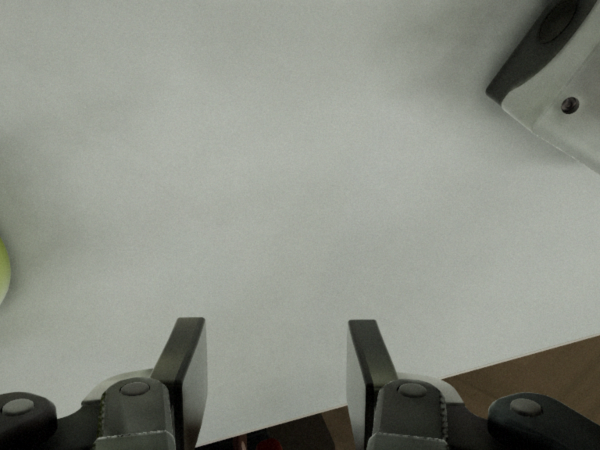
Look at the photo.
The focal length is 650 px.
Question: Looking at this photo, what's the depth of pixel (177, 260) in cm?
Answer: About 33.4 centimeters.

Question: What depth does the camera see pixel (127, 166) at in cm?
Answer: About 30.9 centimeters.

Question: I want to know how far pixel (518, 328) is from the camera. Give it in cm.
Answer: About 36.3 centimeters.

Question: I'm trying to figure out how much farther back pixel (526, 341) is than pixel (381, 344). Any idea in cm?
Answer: About 22.3 centimeters.

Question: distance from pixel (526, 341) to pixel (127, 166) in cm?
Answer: About 23.5 centimeters.

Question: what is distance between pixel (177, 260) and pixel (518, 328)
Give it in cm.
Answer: About 18.9 centimeters.

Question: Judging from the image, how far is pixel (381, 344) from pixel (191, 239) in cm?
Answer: About 19.9 centimeters.

